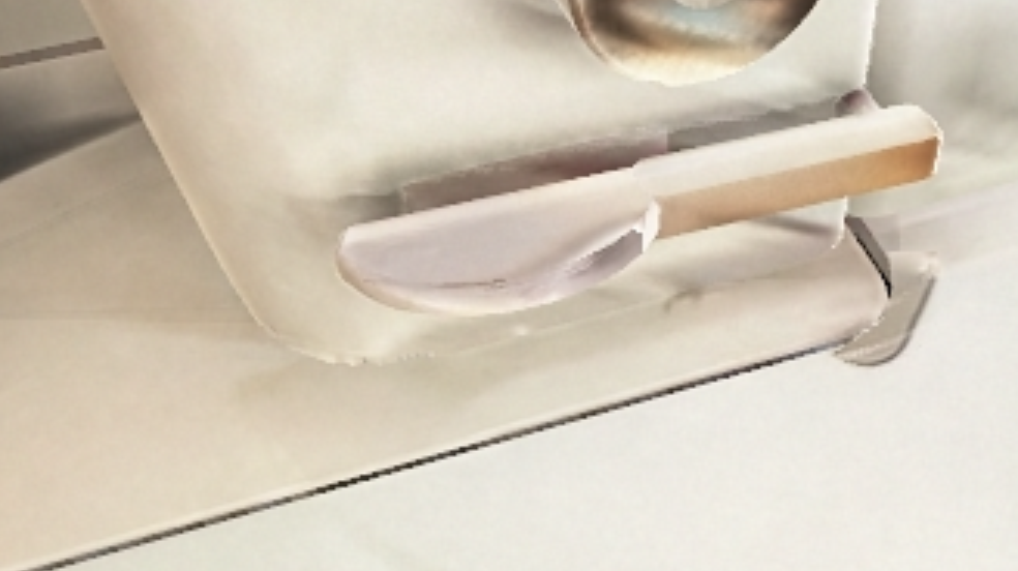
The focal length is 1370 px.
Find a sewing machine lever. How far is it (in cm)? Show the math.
Position in the image: (476, 252)
Edges: (353, 290), (939, 132)
Apparent size = √((939 − 353)² + (290 − 132)²) = 607 px
Physical size ≈ 12.7 cm
Depth = focal length × physical size ÷ apparent size = 1370 × 12.7 ÷ 607 = 28.7 cm
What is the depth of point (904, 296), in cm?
33.0
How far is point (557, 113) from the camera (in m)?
0.279
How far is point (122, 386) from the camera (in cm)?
31.2
